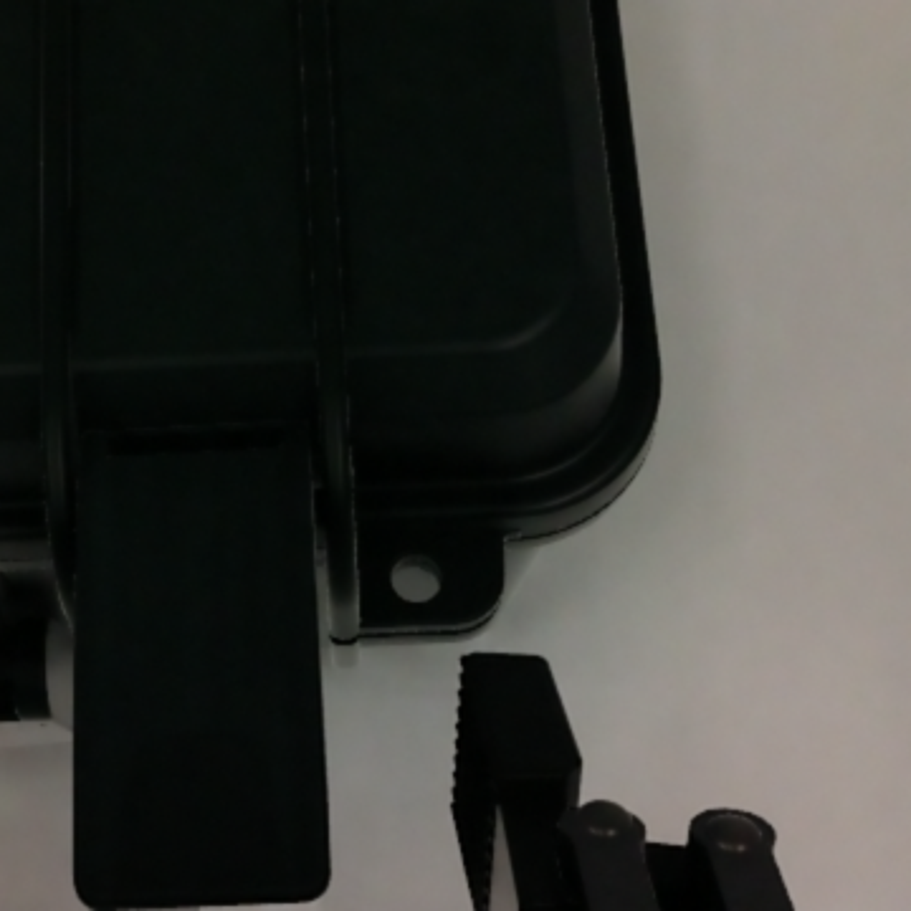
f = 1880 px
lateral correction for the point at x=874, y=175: right
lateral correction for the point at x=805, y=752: right
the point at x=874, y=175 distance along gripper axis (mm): 185
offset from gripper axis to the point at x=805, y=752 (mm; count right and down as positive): (96, 75)
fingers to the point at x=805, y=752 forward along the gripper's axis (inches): 4
